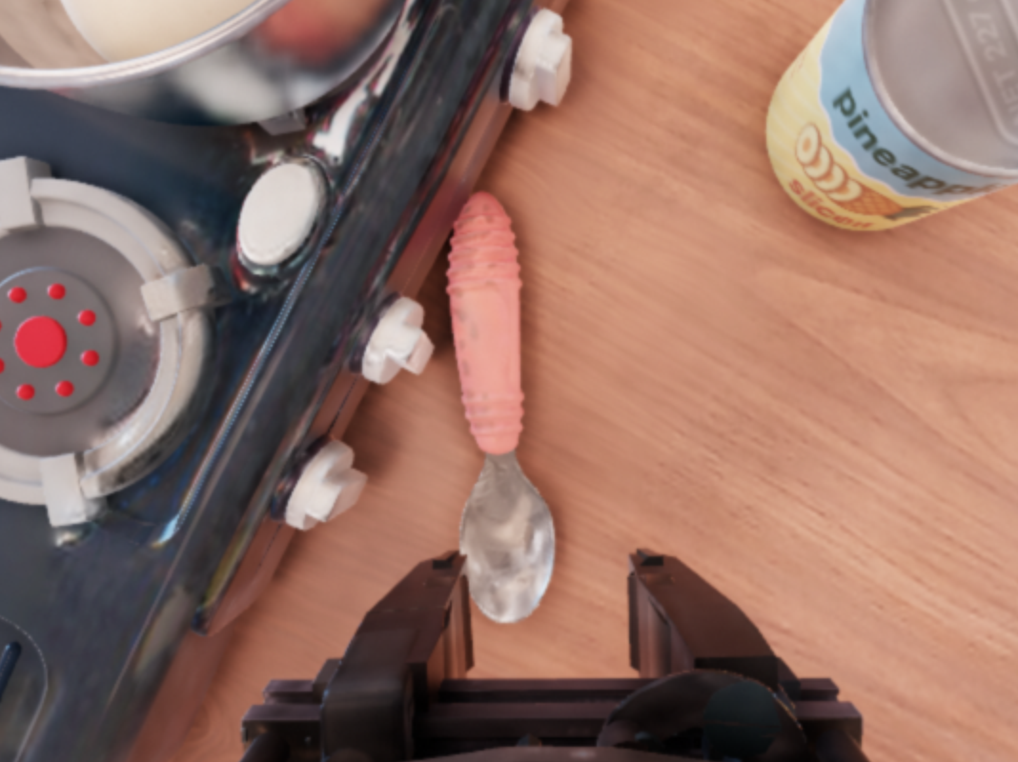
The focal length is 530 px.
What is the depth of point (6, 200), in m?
0.132
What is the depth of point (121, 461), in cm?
13.2
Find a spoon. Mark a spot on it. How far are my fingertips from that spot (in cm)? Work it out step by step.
Where the fingertips would meet: pixel (548, 600), depth ≈ 13.4 cm
Spoon: pixel (508, 572), depth ≈ 17.3 cm
Ahead = object depth - fingertip depth = 17.3 - 13.4 = 3.9 cm
Right of the fingertips ≈ -1.2 cm
Down from the fingertips ≈ 0.9 cm
Total distance = sqrt(ahead^2 + right^2 + down^2) = sqrt(3.9^2 + (-1.2)^2 + 0.9^2) = 4.2 cm
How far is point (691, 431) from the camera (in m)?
0.176
